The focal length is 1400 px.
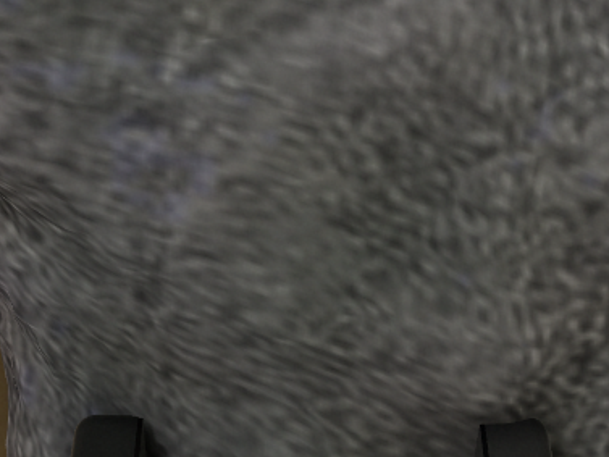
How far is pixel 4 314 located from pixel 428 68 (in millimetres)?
55

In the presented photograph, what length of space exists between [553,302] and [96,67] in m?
0.048

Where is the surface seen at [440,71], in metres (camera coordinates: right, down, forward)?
(0.011, -0.013, 0.116)

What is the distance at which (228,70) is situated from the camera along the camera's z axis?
0.368 ft

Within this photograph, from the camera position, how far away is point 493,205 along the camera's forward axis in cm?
12.4

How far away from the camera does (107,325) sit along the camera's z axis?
0.130 meters

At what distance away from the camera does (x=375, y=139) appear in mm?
119

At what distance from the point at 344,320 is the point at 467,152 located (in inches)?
0.76

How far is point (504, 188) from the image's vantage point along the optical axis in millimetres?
122

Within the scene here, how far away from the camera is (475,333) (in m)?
0.129

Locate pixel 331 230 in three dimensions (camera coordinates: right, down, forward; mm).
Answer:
(2, 0, 122)

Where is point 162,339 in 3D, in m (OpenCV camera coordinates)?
(-0.013, 0.010, 0.130)

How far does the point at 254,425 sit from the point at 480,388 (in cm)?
2.2

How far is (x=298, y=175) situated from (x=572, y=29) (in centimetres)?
2.6

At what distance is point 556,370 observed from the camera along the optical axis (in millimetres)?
135

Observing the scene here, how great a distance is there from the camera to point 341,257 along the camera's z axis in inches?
4.88

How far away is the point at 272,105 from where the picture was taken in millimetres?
114
